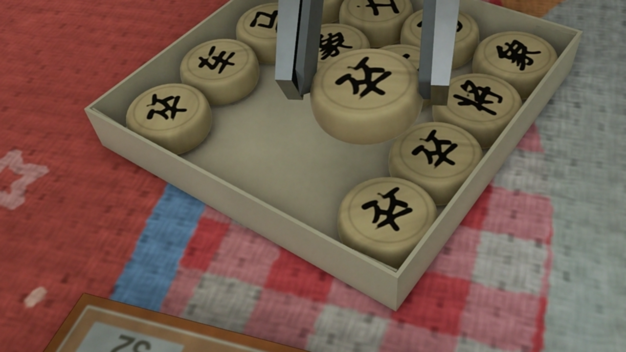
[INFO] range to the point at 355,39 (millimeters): 242
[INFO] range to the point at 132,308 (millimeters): 164
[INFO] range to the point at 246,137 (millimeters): 228
